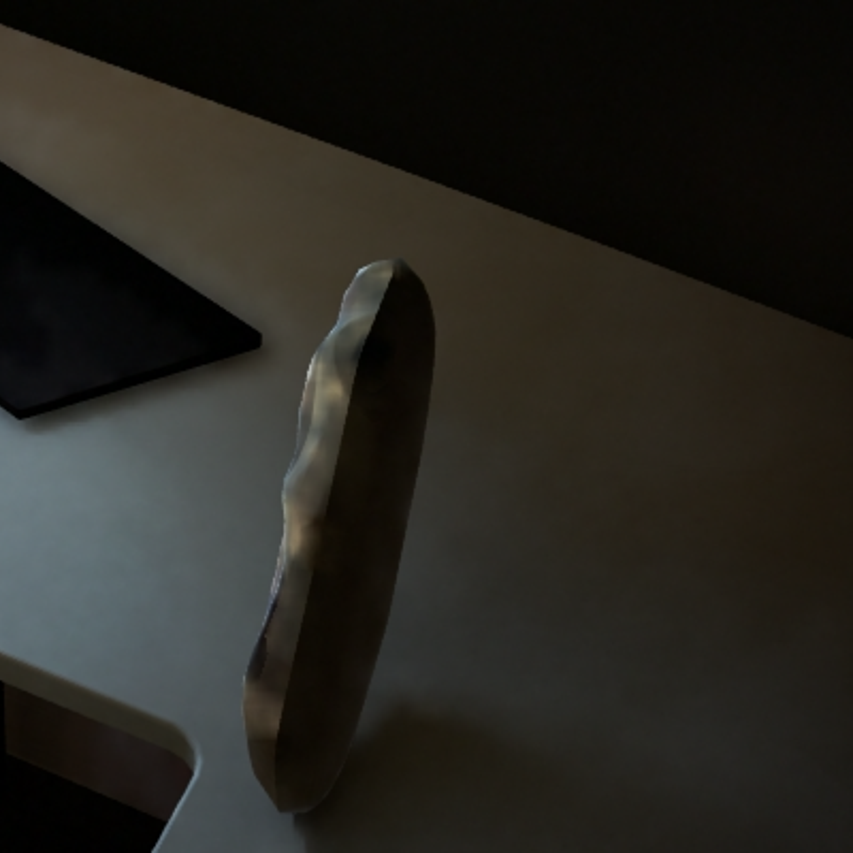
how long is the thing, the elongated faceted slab 0.3 m
